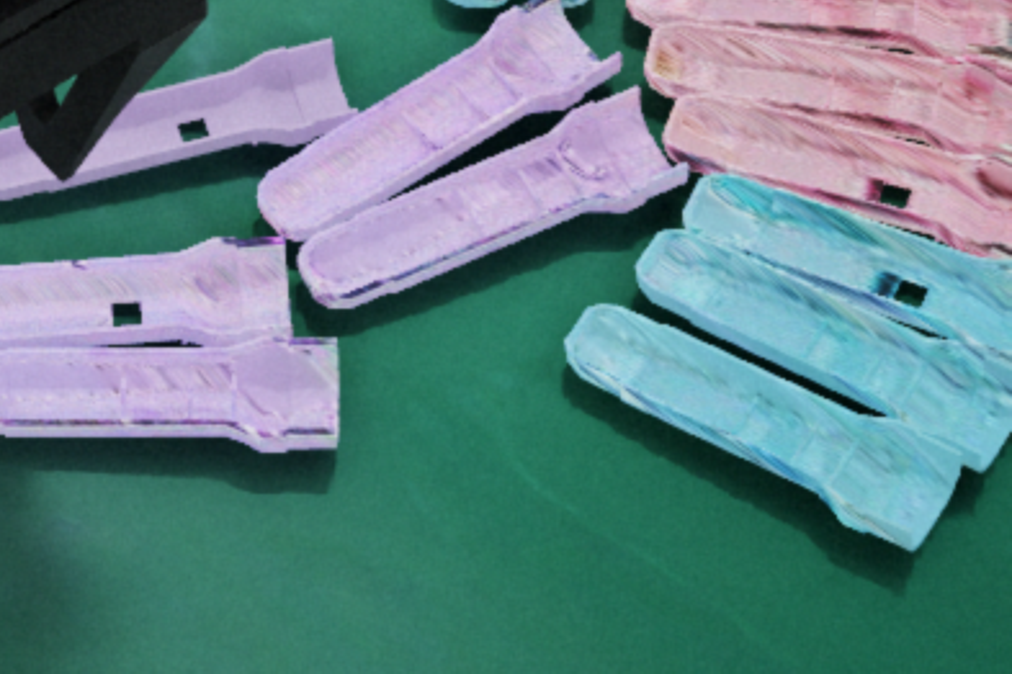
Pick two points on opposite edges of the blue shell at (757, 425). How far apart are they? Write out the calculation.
Actual size ≈ 9.1 cm
Endpoints: (564, 346), (947, 503)
Apparent size = √((947 − 564)² + (503 − 346)²) = 414 px
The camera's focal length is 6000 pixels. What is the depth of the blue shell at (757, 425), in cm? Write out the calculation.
Depth = focal length × actual size / apparent size = 6000 × 9.1 / 414 = 131.9 cm
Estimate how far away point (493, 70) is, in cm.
136.7
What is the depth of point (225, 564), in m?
1.296
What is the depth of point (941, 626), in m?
1.288
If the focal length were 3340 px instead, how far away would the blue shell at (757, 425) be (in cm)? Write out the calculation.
Depth = focal length × actual size / apparent size = 3340 × 9.1 / 414 = 73.4 cm
